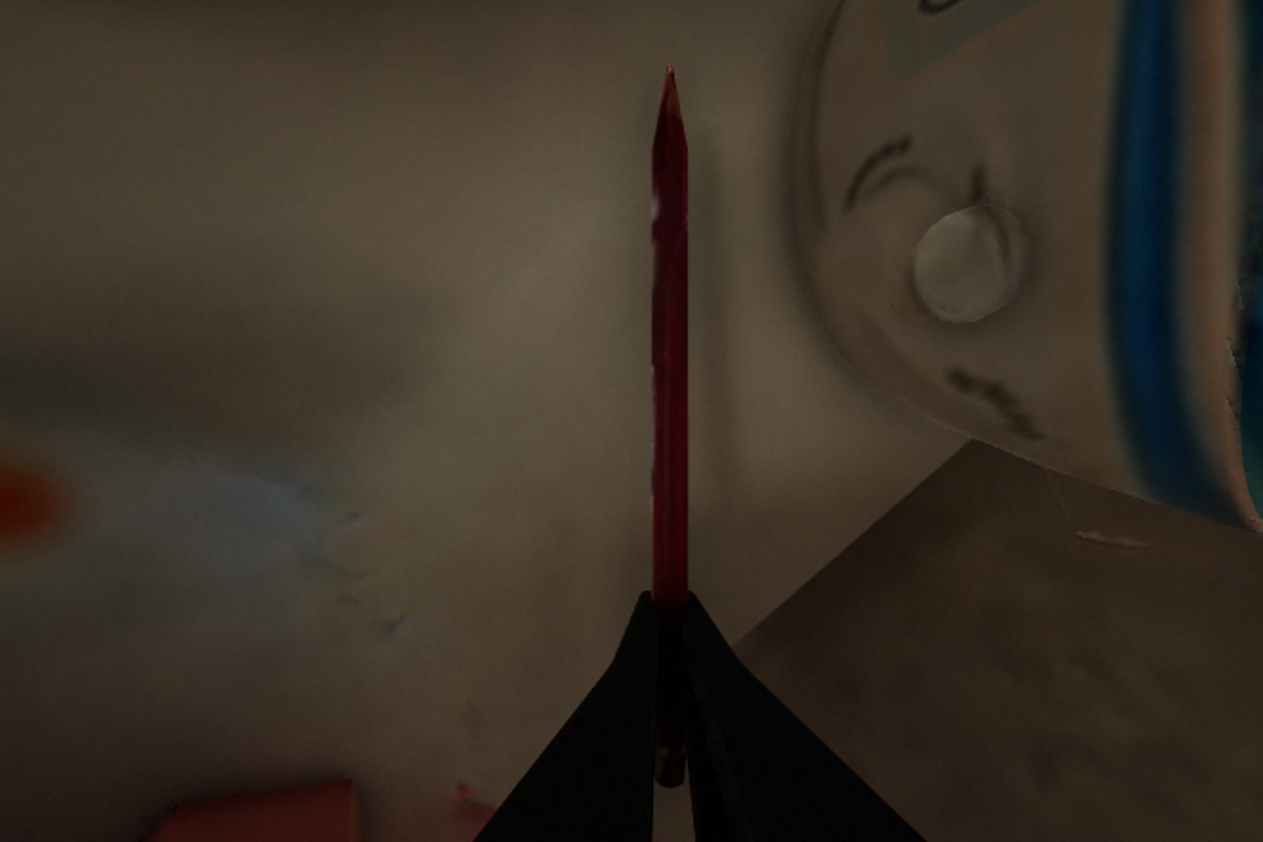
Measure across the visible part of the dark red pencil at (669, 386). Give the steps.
True size ≈ 16.0 cm
Edges: (669, 64), (669, 788)
Size in the image = 788 - 64 = 724 px
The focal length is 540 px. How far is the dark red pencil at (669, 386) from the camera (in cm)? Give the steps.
Depth = focal length · true size / size in the image = 540 · 16.0 / 724 = 11.9 cm
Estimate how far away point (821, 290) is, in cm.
17.8
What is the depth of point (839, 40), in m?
0.149
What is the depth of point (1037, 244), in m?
0.105
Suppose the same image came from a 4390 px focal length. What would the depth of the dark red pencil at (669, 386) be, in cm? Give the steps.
Depth = focal length · true size / size in the image = 4390 · 16.0 / 724 = 97.0 cm
